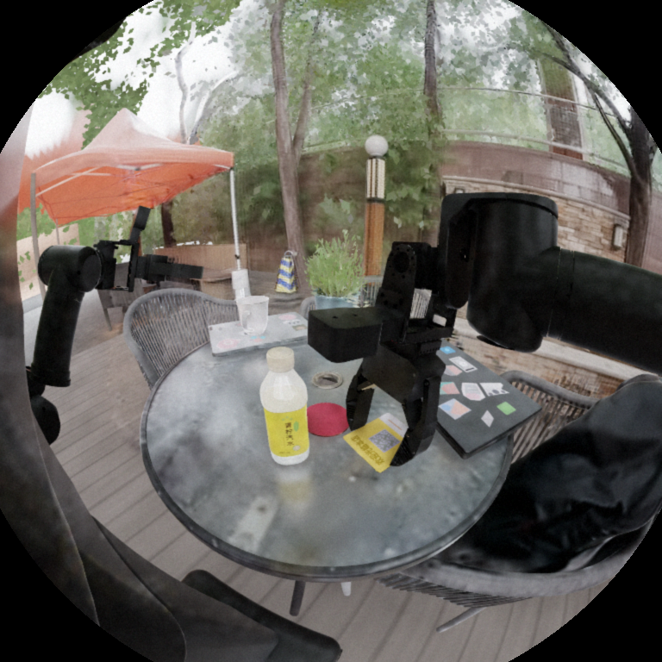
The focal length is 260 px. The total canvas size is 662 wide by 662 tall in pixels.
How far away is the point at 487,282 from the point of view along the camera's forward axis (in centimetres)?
17.3

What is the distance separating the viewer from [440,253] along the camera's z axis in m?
0.204

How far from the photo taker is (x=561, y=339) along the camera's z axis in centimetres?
14.4

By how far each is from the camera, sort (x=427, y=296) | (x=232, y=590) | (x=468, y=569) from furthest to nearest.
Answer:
1. (x=427, y=296)
2. (x=232, y=590)
3. (x=468, y=569)

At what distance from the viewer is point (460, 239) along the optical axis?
0.209 m

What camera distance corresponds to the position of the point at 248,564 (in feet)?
0.620

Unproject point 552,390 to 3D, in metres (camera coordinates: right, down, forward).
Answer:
(0.585, 0.156, 0.496)

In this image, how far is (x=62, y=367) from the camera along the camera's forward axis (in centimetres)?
24.7

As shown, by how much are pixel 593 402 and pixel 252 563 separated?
0.769 metres

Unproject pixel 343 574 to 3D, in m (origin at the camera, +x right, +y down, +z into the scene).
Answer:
(0.013, 0.251, 0.183)

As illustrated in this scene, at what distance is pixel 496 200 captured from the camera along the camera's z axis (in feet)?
0.513

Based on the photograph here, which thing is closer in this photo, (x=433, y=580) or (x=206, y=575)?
(x=433, y=580)

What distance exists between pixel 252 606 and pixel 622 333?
86.1 cm

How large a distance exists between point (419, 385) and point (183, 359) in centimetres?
58.6

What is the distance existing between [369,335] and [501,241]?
0.127 m

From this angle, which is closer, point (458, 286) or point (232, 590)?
point (458, 286)

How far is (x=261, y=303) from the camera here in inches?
25.71
